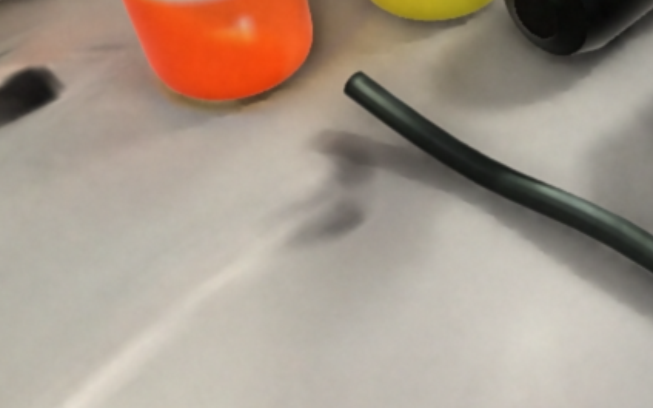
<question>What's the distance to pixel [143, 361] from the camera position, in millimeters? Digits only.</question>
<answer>184</answer>
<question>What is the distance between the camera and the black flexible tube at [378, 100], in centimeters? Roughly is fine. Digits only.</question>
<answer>21</answer>
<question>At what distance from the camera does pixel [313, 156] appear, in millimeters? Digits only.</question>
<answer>216</answer>
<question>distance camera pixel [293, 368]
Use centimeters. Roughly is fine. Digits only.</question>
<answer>18</answer>
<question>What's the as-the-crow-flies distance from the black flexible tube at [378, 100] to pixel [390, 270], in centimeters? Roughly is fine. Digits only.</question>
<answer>5</answer>
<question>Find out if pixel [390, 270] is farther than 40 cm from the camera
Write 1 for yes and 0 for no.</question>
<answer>0</answer>
